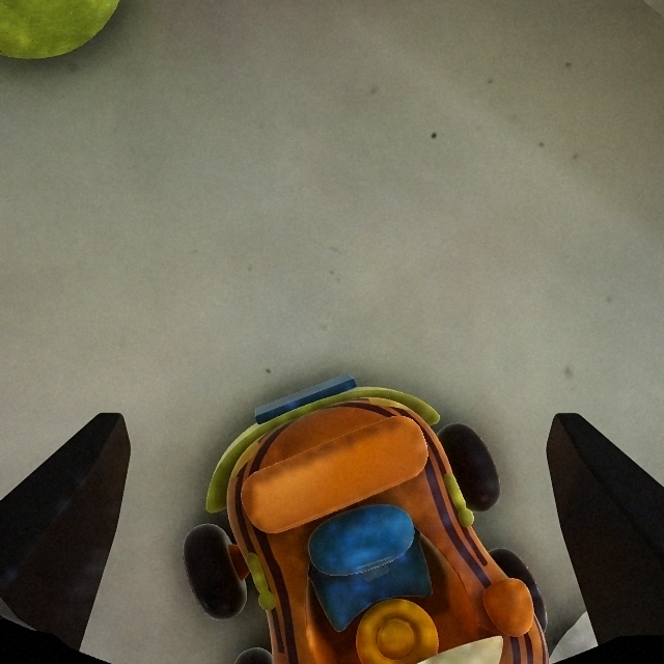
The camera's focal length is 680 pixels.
(1) Going by depth from the camera, is the orange tiger toy car at pixel (346, 564) the nearer one relative to point (541, 270)?
Solution: Yes
(2) How far back from point (85, 529) is point (593, 248) along the optical axis? Tell me briefly.
Solution: Looks like 13 cm.
(3) depth of point (93, 74)
Tell me briefly.
Solution: Around 22 cm.
(4) Is point (112, 487) further away from the camera than point (49, 405)?
Solution: No
(5) I want to know how far point (271, 68) is from the orange tiger toy car at pixel (346, 564). Tell me briefly.
Solution: Roughly 16 cm in a straight line.
(6) Compute the norm of the vector from point (49, 405) to point (85, 529). Tell me briefly.
Solution: Close to 12 cm.
(7) Find the depth of point (271, 68). Tell me briefly.
Solution: The camera is 23 cm from point (271, 68).
(8) Taking depth into account, what's the distance between point (112, 487) and point (593, 248)? Tell me briefly.
Solution: Approximately 19 cm.
